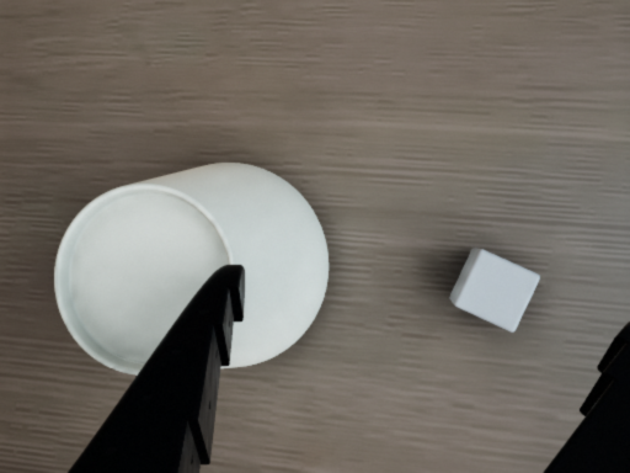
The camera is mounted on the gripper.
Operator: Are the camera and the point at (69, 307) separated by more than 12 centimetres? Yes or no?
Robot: Yes.
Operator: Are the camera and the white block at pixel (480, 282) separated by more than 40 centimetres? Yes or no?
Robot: No.
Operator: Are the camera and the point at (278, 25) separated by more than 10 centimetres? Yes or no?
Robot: Yes.
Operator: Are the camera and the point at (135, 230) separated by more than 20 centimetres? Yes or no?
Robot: No.
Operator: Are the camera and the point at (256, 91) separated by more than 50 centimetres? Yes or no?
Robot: No.
